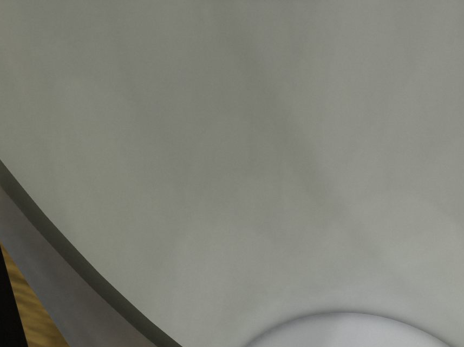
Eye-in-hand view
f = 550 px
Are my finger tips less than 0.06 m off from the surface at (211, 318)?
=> Yes
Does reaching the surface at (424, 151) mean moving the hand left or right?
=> right
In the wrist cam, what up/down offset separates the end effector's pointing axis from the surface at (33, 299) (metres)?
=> down: 0.044
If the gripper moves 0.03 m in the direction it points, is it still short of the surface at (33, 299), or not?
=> Yes
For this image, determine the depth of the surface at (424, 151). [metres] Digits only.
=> 0.098
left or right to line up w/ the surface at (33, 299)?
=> left
